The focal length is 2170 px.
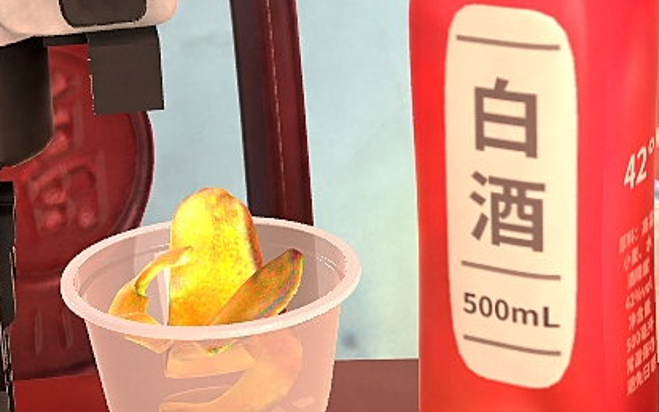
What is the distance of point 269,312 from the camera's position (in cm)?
81.5

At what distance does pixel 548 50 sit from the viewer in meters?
0.754

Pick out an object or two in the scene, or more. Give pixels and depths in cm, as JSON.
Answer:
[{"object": "yellow banana peel", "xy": [217, 234], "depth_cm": 89.3}, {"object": "clear tub", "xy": [172, 404], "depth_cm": 82.9}]

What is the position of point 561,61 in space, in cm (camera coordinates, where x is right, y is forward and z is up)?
(7.9, 75.5, 5.0)

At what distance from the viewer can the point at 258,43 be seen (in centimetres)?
147.5

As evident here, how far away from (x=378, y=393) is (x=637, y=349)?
0.140 meters

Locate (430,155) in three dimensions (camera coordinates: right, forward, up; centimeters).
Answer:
(3.7, 79.5, 1.8)

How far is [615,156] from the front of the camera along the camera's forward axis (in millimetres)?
782

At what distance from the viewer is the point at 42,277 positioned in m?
1.440

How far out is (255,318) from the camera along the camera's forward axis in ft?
2.678

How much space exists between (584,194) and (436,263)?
0.066 meters

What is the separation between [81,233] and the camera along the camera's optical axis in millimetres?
1450

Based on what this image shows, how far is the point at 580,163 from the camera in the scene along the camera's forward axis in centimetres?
76.9

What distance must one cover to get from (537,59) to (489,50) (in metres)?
0.018
